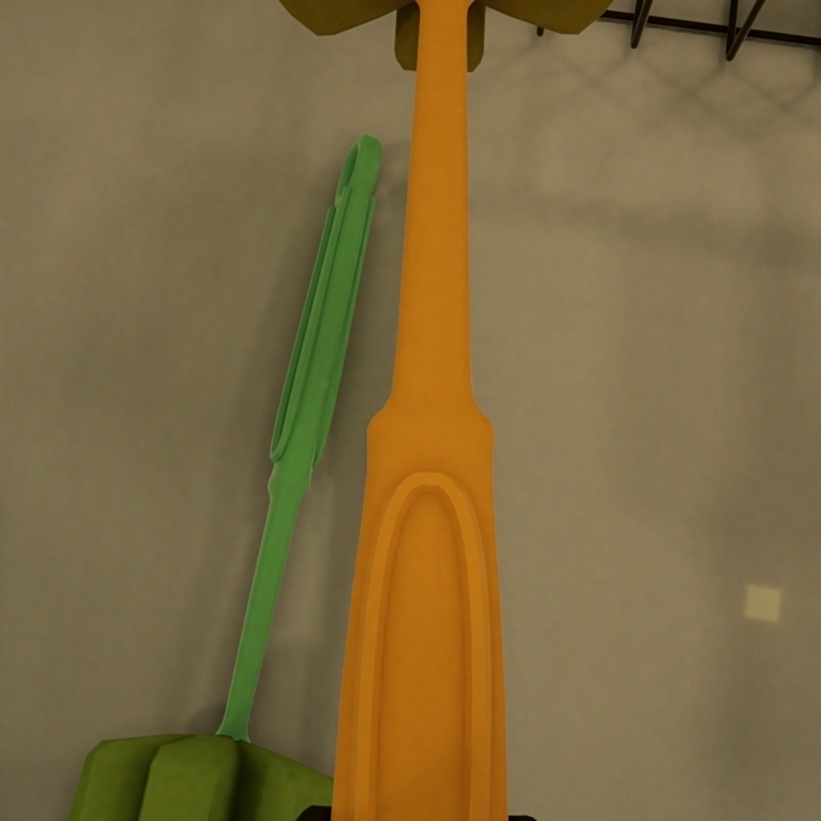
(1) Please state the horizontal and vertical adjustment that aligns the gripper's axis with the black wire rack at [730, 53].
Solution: Right by 0.081m, up by 0.079m.
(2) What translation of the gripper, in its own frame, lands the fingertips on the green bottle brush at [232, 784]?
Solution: Left by 0.037m, down by 0.046m, forward by 0.057m.
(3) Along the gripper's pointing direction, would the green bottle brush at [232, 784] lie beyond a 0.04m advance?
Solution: Yes.
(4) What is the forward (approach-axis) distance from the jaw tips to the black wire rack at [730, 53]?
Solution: Around 0.219m.
